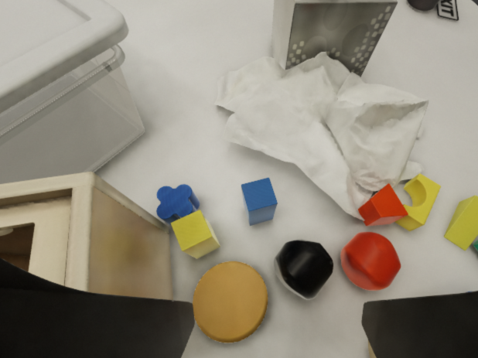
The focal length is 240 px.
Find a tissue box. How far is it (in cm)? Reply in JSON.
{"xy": [350, 29], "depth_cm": 27.7}
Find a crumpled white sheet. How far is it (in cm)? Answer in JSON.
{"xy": [369, 128], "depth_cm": 27.9}
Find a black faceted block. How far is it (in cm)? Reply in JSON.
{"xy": [302, 272], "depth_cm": 22.1}
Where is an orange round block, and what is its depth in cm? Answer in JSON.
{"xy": [240, 305], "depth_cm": 23.8}
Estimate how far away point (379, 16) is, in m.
0.27
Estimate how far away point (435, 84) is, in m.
0.40
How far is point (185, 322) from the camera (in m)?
0.10
